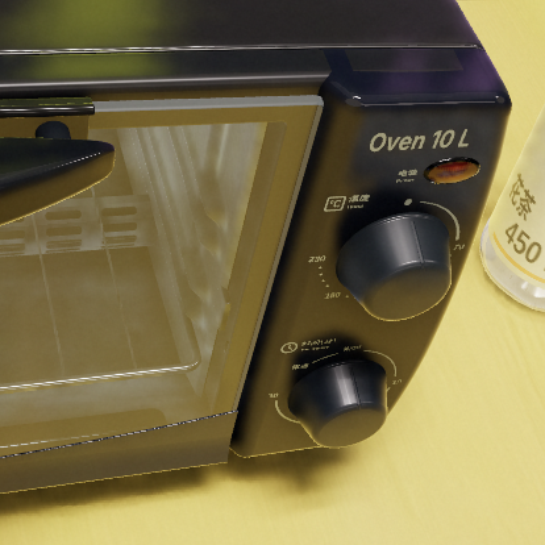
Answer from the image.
Which is farther out, point (x=373, y=249) or point (x=9, y=525)? Answer: point (x=9, y=525)
Which is farther out, point (x=431, y=394) or point (x=398, y=302)? Answer: point (x=431, y=394)
Which is farther out, point (x=234, y=473) or point (x=352, y=154)? Answer: point (x=234, y=473)
